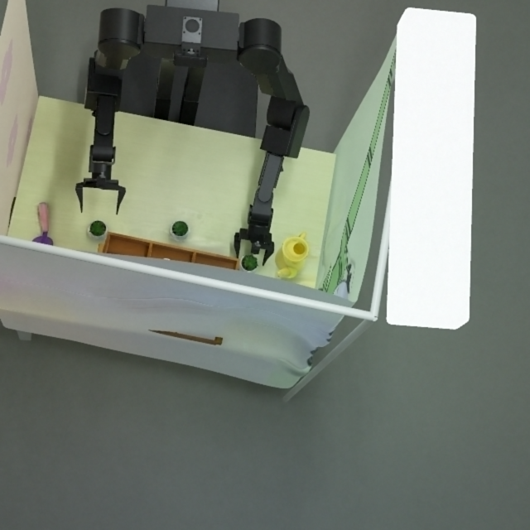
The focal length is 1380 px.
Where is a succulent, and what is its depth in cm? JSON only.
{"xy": [97, 233], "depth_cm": 432.7}
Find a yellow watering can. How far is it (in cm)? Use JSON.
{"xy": [291, 256], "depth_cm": 431.2}
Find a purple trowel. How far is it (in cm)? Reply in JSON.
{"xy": [45, 218], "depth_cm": 433.0}
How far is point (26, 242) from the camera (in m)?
3.360
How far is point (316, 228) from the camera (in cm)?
445.3
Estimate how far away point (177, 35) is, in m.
3.841
